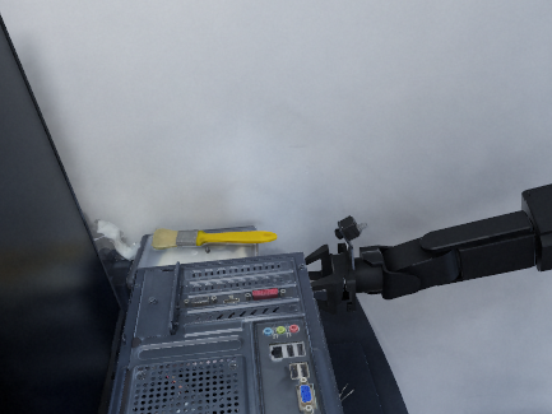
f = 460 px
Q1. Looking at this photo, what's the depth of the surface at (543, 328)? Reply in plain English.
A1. Approximately 98 cm.

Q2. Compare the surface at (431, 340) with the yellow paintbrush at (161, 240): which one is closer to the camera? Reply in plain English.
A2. I'd say the yellow paintbrush at (161, 240).

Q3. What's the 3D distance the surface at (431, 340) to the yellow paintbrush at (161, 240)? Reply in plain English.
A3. It comes to 62 cm.

